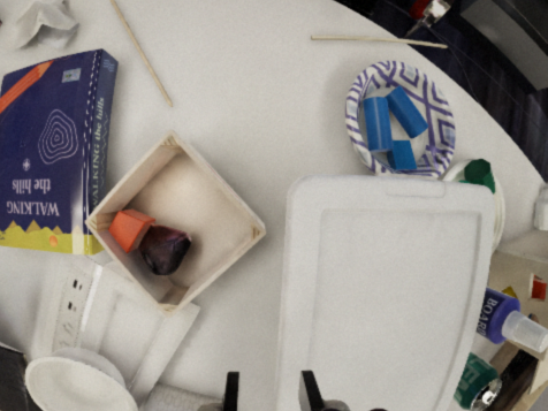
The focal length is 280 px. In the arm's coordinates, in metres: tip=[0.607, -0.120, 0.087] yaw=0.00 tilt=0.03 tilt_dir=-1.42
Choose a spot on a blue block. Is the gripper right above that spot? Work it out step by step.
Blue block: pixel (402, 149)
Going straight down, the gripper lands at: (260, 285)
Offset right in the picture: about 0.165 m
Offset up in the picture: about 0.159 m
Picture right, in the arm's axes = (cos(yaw), sin(yaw)) = (cos(0.00), sin(0.00)) = (1.000, 0.000)
Picture up, in the arm's axes = (-sin(yaw), cos(yaw)) = (0.000, 1.000)
Move = offset right * picture right + offset up * picture up = 0.165 * (1.000, 0.000) + 0.159 * (0.000, 1.000) = (0.165, 0.159) m
Goal = tip + move = (0.607, -0.120) + (0.165, 0.159) = (0.772, 0.039) m
Distance to move = sqrt(0.165^2 + 0.159^2) = 0.229 m
Lined up (within 0.02 m)? 0.229 >= 0.02, so no
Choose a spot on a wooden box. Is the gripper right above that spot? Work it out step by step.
Wooden box: pixel (210, 213)
Going straight down, the gripper lands at: (260, 285)
Offset right in the picture: about -0.056 m
Offset up in the picture: about 0.084 m
Picture right, in the arm's axes = (cos(yaw), sin(yaw)) = (cos(0.00), sin(0.00)) = (1.000, 0.000)
Picture up, in the arm's axes = (-sin(yaw), cos(yaw)) = (0.000, 1.000)
Move = offset right * picture right + offset up * picture up = -0.056 * (1.000, 0.000) + 0.084 * (0.000, 1.000) = (-0.056, 0.084) m
Goal = tip + move = (0.607, -0.120) + (-0.056, 0.084) = (0.551, -0.036) m
Distance to move = sqrt((-0.056)^2 + 0.084^2) = 0.101 m
Lined up (within 0.02 m)? 0.101 >= 0.02, so no
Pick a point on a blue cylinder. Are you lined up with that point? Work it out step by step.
Blue cylinder: pixel (405, 107)
Going straight down, the gripper lands at: (260, 285)
Offset right in the picture: about 0.166 m
Offset up in the picture: about 0.206 m
Picture right, in the arm's axes = (cos(yaw), sin(yaw)) = (cos(0.00), sin(0.00)) = (1.000, 0.000)
Picture up, in the arm's axes = (-sin(yaw), cos(yaw)) = (0.000, 1.000)
Move = offset right * picture right + offset up * picture up = 0.166 * (1.000, 0.000) + 0.206 * (0.000, 1.000) = (0.166, 0.206) m
Goal = tip + move = (0.607, -0.120) + (0.166, 0.206) = (0.773, 0.086) m
Distance to move = sqrt(0.166^2 + 0.206^2) = 0.265 m
Lined up (within 0.02 m)? 0.265 >= 0.02, so no
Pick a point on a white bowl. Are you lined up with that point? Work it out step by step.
White bowl: pixel (59, 377)
Going straight down, the gripper lands at: (260, 285)
Offset right in the picture: about -0.285 m
Offset up in the picture: about -0.153 m
Picture right, in the arm's axes = (cos(yaw), sin(yaw)) = (cos(0.00), sin(0.00)) = (1.000, 0.000)
Picture up, in the arm's axes = (-sin(yaw), cos(yaw)) = (0.000, 1.000)
Move = offset right * picture right + offset up * picture up = -0.285 * (1.000, 0.000) + (-0.153) * (0.000, 1.000) = (-0.285, -0.153) m
Goal = tip + move = (0.607, -0.120) + (-0.285, -0.153) = (0.322, -0.273) m
Distance to move = sqrt((-0.285)^2 + (-0.153)^2) = 0.323 m
Lined up (within 0.02 m)? 0.323 >= 0.02, so no
